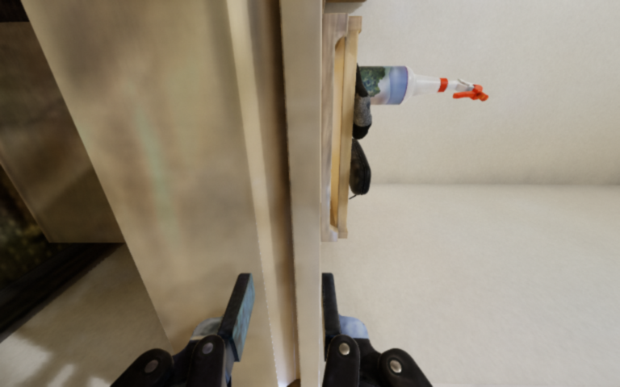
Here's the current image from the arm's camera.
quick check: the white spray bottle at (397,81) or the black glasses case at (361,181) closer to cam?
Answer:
black glasses case
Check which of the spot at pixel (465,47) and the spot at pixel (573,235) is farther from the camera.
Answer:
spot at pixel (465,47)
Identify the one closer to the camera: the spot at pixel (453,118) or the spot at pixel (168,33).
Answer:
spot at pixel (168,33)
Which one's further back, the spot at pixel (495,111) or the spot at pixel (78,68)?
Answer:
spot at pixel (495,111)
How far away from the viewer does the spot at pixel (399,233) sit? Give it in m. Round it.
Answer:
0.67
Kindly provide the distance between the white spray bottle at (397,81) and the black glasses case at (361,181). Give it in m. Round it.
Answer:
0.27
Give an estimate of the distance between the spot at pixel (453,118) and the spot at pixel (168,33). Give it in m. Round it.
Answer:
1.06
